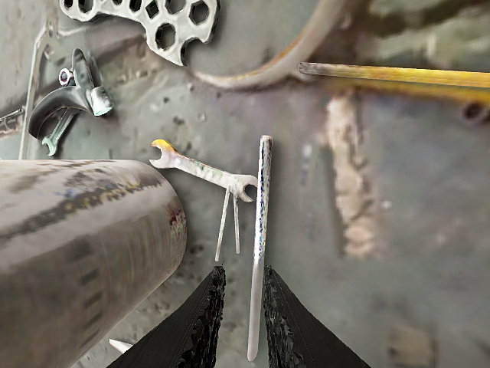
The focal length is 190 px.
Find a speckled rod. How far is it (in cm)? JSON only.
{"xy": [267, 164], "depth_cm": 11.3}
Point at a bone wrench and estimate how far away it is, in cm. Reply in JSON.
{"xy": [202, 31], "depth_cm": 12.0}
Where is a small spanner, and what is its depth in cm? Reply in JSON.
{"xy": [169, 157], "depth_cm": 14.2}
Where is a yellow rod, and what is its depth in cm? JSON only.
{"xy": [357, 73], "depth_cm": 9.3}
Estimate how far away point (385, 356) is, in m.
0.116
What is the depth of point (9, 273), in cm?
6.0
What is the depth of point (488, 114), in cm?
8.8
